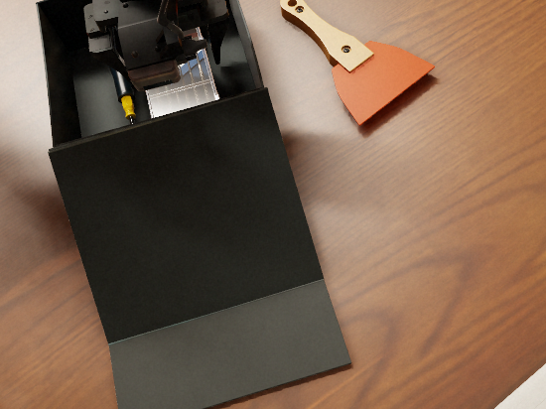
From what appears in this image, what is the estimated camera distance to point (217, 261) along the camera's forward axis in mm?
512

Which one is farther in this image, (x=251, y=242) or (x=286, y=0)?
(x=286, y=0)

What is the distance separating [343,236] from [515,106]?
0.725 ft

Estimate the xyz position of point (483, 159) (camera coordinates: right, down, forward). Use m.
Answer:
(0.203, -0.043, 0.551)

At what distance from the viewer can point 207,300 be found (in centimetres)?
51.2

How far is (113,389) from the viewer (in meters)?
0.50

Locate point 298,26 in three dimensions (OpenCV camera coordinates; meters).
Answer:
(0.028, -0.197, 0.641)

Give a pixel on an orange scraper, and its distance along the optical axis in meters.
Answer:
(356, 72), 0.593 meters

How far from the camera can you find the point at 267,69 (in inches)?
24.56

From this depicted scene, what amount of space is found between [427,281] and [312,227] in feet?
0.38

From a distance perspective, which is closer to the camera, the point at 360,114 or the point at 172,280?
the point at 172,280

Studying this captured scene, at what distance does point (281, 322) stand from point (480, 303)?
0.570 feet

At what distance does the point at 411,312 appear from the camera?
497 mm

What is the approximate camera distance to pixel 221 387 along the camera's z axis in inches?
19.01

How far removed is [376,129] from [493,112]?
0.12 m

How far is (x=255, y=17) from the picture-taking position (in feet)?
2.16

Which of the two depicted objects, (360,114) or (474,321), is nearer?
(474,321)

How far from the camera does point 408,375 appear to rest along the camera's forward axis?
18.68 inches
